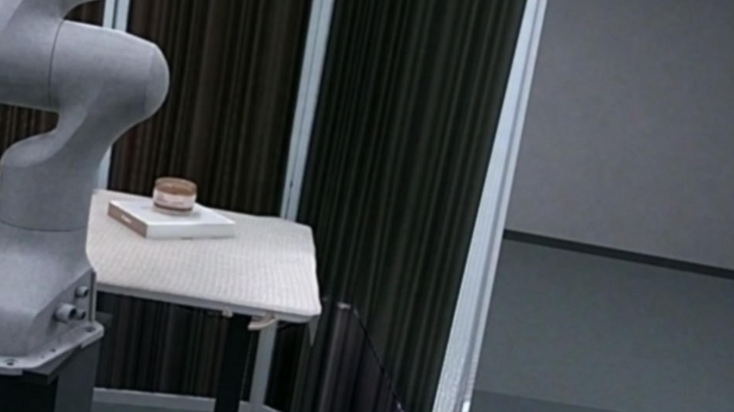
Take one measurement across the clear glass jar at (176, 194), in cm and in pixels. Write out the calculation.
True size ≈ 8.5 cm
Opposite edges: (153, 191), (195, 197)
Size in the image = √((195 − 153)² + (197 − 191)²) = 42 px
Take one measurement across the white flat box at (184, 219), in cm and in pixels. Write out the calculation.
True size ≈ 22.9 cm
Opposite edges: (115, 219), (229, 219)
Size in the image = 229 − 115 = 114 px
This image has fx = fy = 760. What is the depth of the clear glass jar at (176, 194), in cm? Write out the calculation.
Depth = focal length × true size / size in the image = 760 × 8.5 / 42 = 153.8 cm
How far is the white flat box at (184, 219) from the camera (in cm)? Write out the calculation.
Depth = focal length × true size / size in the image = 760 × 22.9 / 114 = 152.7 cm
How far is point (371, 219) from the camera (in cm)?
199.7
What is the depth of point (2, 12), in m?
0.87
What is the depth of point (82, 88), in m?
0.89
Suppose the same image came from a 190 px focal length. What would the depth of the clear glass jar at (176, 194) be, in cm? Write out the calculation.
Depth = focal length × true size / size in the image = 190 × 8.5 / 42 = 38.5 cm
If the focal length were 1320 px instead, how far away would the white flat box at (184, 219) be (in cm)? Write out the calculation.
Depth = focal length × true size / size in the image = 1320 × 22.9 / 114 = 265.2 cm
